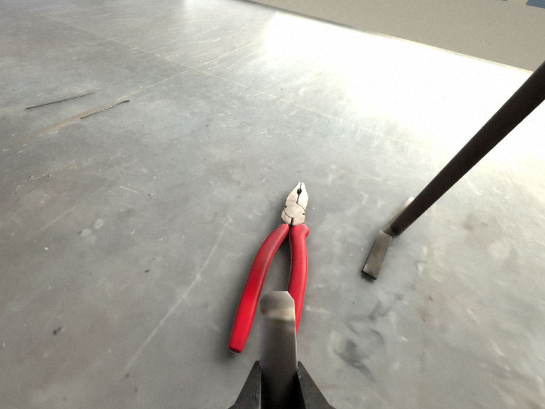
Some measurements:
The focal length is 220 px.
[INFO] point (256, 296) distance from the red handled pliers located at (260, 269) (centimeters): 3
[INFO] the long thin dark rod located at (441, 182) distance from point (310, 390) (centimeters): 25
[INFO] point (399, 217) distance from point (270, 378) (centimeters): 28
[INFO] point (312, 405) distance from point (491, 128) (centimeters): 25
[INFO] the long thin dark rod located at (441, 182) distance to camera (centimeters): 24
